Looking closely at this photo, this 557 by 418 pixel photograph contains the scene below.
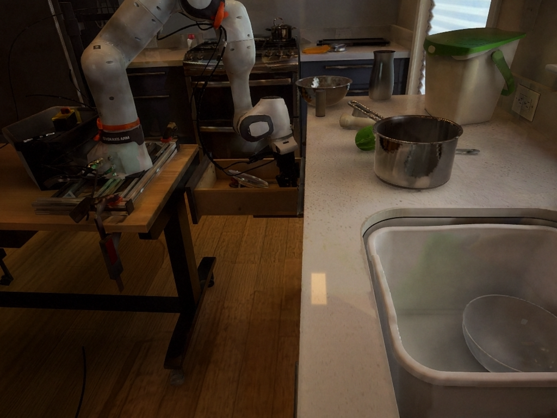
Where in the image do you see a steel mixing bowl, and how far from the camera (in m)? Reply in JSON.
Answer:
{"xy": [332, 88], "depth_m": 1.209}

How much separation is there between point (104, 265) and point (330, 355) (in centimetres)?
192.9

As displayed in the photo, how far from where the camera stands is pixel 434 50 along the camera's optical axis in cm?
101.2

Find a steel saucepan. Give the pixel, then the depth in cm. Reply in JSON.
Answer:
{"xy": [403, 151], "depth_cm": 70.1}

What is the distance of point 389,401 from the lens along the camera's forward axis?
36.8 cm

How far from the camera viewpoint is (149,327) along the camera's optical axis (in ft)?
5.39

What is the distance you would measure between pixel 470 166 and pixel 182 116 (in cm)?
216.6

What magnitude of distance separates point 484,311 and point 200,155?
2280mm

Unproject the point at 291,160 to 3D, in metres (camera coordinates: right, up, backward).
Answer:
(0.044, 0.169, -1.265)

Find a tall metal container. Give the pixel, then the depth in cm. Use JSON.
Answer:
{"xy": [381, 63], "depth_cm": 126.0}

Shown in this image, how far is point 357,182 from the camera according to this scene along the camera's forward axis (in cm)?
78.2

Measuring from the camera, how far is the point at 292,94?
2.42 m

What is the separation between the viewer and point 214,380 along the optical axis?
1405 mm

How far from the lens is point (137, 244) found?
86.82 inches

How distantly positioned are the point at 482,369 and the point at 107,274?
185.0cm

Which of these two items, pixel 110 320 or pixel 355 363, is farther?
pixel 110 320

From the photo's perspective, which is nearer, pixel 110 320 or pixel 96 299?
pixel 96 299

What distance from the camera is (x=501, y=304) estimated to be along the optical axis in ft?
2.24

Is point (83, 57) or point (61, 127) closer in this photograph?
point (83, 57)

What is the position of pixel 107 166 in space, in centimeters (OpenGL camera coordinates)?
(-54.6, 13.5, -116.9)
